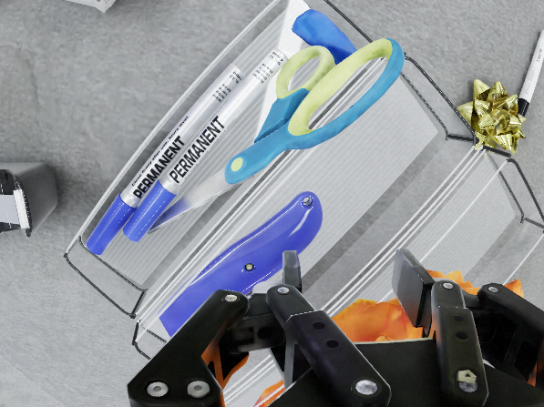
(1) The gold bow seen at (504, 129): how far in front of the fingers, along the direction the hand points? Report lengths in cm. A rough figure will do.
Solution: 11
(2) Tell me the sideways offset of the marker seen at (192, 155) relative to the end effector. Report lengths in cm. A rough figure will do.
Solution: left by 9
(3) Quick sanity check: is the point at (12, 291) closer than 10 cm to the end effector tips? Yes or no?
Solution: no
(4) how to center the jaws on the gold bow seen at (504, 129)? left or right, up or down, how much
Report lengths in cm. A rough figure will do.
Solution: right by 16 / up by 7
(5) tcp to the point at (218, 128) along the approach axis, how far
Report lengths in cm. A rough figure will do.
Solution: 7
